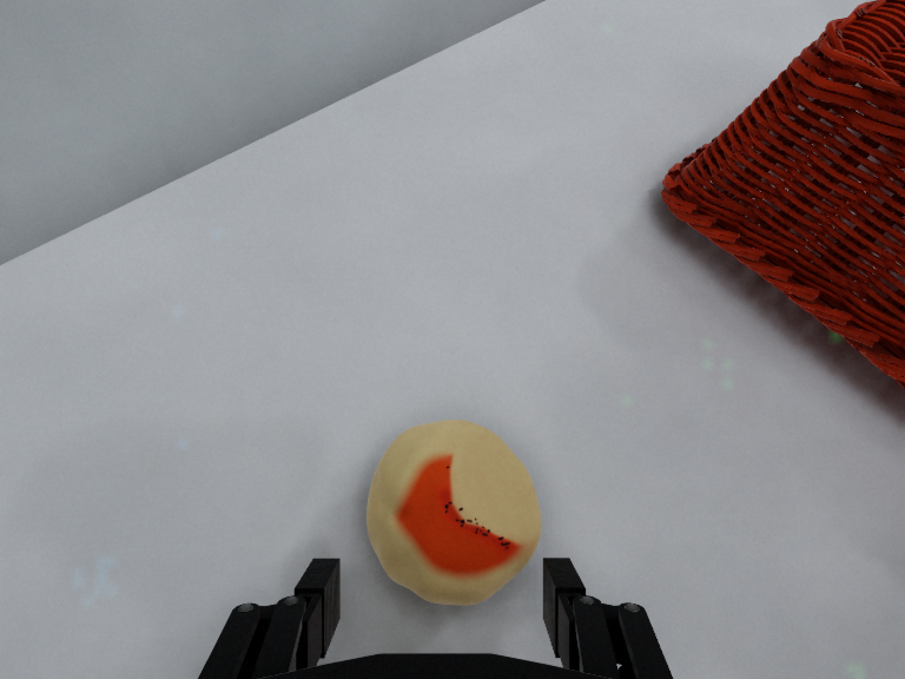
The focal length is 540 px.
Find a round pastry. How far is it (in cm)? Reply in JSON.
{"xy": [487, 523], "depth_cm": 16.1}
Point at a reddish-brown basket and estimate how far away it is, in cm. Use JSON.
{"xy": [869, 328], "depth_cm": 21.9}
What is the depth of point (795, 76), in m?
0.22
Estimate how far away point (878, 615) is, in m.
0.19
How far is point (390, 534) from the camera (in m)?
0.16
